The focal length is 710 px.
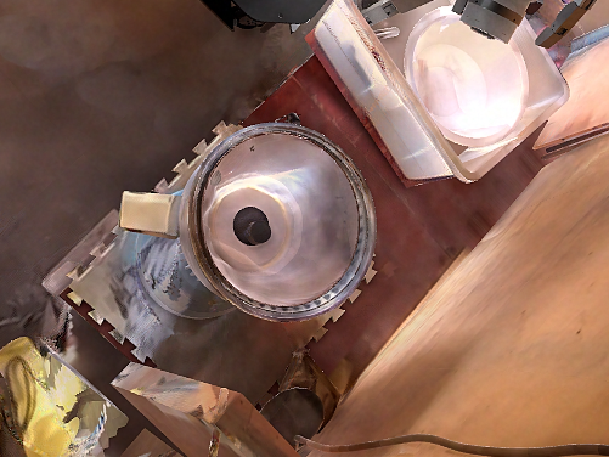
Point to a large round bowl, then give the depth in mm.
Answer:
(317, 192), 1253 mm

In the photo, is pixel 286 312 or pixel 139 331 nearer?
pixel 286 312

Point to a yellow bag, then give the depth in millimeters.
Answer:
(52,445), 1745 millimeters

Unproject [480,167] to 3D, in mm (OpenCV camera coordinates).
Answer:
(415, -144, 1666)

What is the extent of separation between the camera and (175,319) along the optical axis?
5.315 ft

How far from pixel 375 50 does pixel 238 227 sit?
0.602 m

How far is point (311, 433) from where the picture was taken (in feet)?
5.209

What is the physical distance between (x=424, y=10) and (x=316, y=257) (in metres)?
0.930

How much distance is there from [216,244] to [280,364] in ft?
1.857

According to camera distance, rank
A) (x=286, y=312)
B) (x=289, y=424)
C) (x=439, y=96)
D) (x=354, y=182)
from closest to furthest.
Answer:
(x=286, y=312) < (x=354, y=182) < (x=289, y=424) < (x=439, y=96)

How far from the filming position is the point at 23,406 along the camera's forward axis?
1722 mm

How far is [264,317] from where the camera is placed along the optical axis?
1.103 m

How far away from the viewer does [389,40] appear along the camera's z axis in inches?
71.34

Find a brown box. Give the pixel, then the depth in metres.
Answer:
[212,416], 1.165 metres

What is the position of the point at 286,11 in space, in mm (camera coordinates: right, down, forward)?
(-49, -586, 1912)

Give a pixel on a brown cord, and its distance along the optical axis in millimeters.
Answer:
(481,451), 996 millimeters

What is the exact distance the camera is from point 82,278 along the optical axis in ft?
5.087

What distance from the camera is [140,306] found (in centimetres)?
159.2

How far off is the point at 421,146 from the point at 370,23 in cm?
31.8

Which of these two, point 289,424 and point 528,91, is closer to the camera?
point 289,424

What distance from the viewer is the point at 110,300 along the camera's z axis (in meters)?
1.568
